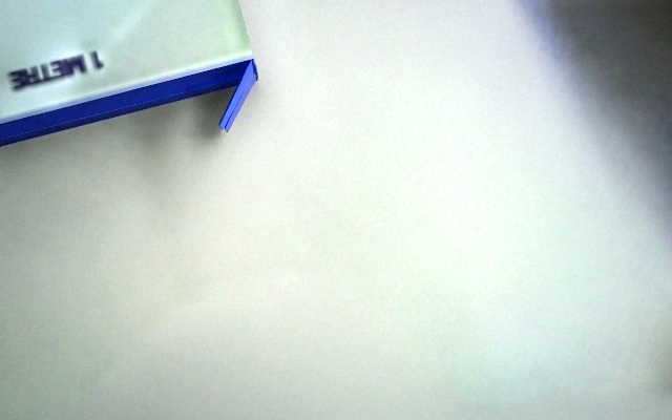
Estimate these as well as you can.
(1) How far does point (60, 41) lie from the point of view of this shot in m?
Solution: Approx. 0.203 m
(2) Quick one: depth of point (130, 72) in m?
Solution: Approx. 0.204 m
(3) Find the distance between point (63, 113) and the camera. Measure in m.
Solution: Approx. 0.210 m
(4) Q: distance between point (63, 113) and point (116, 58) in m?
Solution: Approx. 0.022 m
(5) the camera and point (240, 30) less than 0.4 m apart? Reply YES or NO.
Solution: YES
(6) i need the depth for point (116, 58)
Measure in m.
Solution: Approx. 0.204 m
